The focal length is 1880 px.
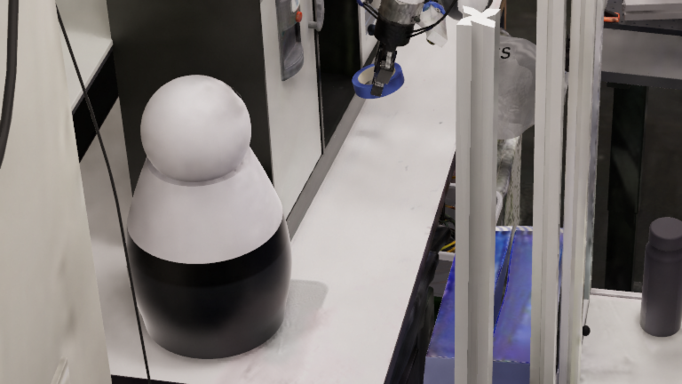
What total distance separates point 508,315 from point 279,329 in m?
0.456

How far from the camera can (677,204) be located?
5.148 meters

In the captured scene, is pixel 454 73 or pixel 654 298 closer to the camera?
pixel 654 298

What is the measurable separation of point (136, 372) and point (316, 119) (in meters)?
0.645

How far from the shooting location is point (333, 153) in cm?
383.1

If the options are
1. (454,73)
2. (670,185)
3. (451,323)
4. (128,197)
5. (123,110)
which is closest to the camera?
(451,323)

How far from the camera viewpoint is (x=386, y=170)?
381.0 cm

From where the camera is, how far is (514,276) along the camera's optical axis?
3284mm

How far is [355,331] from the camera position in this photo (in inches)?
133.89

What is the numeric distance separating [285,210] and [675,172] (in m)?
2.028

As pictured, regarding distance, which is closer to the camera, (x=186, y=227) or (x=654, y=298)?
(x=186, y=227)

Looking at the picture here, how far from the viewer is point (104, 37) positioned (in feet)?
10.992

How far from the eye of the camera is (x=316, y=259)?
11.743ft

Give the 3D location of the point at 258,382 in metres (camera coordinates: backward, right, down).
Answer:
(-3.297, -0.144, 0.335)

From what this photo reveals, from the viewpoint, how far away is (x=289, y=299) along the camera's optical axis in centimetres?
348.4

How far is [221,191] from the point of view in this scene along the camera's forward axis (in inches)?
125.23

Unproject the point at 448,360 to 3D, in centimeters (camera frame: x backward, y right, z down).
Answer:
(-310.2, 17.8, 27.8)

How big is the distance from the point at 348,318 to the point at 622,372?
1.704ft

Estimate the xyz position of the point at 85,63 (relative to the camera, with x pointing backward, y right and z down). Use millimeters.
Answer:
(-3281, -446, -224)

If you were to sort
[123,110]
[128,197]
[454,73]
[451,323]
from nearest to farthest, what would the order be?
1. [451,323]
2. [123,110]
3. [128,197]
4. [454,73]

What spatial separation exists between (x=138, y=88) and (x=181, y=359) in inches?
19.45

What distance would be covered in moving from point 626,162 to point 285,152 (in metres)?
0.993
